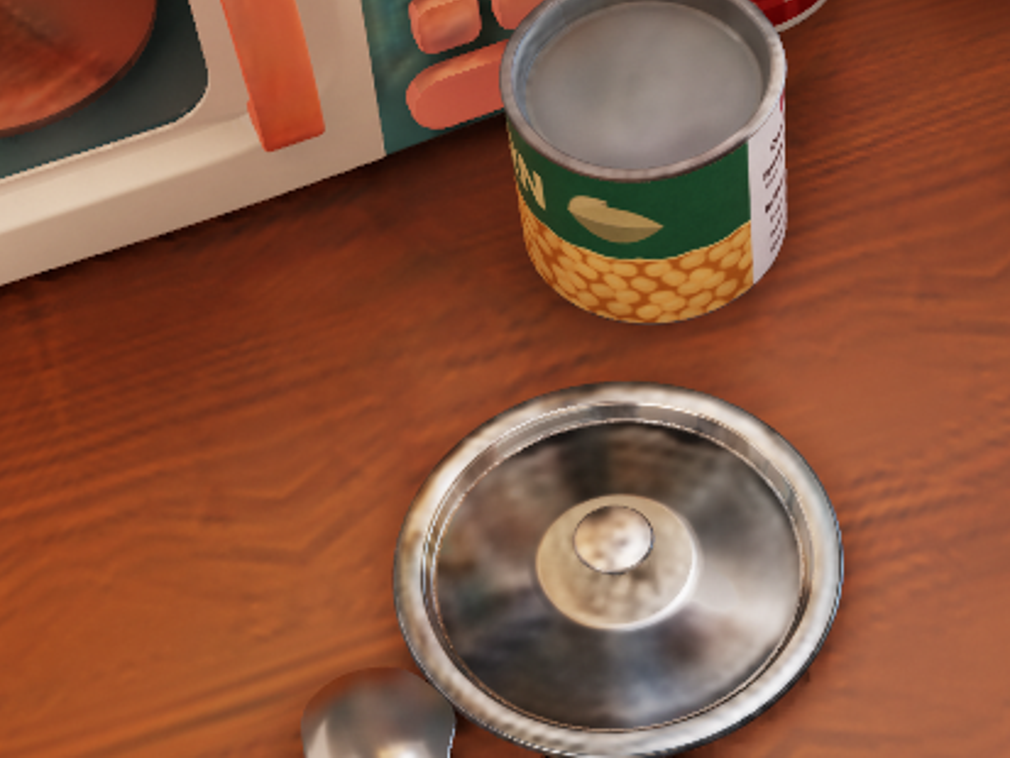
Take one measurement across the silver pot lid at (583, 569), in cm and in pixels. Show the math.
Physical span ≈ 10.0 cm
Endpoints: (393, 569), (843, 569)
Apparent span = 843 - 393 = 450 px
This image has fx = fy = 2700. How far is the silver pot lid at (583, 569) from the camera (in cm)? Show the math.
Distance from the camera = focal length * physical span / apparent span = 2700 * 10.0 / 450 = 60.0 cm
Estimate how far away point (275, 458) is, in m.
0.634
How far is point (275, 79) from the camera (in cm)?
63.0
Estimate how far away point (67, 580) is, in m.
0.618
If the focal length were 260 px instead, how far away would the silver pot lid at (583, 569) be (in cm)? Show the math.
Distance from the camera = focal length * physical span / apparent span = 260 * 10.0 / 450 = 5.8 cm
